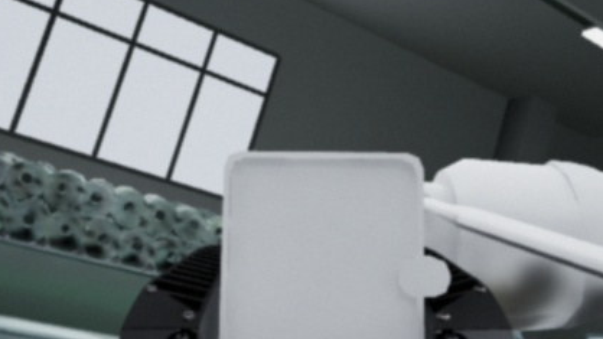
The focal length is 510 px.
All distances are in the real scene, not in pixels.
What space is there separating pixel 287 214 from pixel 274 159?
0.70 inches

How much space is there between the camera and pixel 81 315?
0.576m

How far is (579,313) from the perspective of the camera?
218mm

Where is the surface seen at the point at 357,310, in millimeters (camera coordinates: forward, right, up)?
(155, 17, -44)

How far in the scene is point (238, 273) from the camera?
157 millimetres

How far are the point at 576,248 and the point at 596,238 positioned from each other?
2.10 inches

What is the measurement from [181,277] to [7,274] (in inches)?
23.60

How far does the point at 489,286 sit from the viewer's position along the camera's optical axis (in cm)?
21.3

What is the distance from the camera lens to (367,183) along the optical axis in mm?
159

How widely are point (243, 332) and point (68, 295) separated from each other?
0.573 m

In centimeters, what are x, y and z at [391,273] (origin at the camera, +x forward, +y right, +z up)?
(15.6, 2.8, -3.2)

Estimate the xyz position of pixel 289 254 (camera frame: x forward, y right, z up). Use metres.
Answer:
(0.157, -0.004, -0.027)

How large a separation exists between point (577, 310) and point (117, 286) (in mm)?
694

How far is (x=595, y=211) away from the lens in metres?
0.217

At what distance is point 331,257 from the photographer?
157mm

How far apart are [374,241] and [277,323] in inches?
1.54

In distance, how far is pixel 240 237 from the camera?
15.9cm

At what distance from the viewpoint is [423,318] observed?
152mm
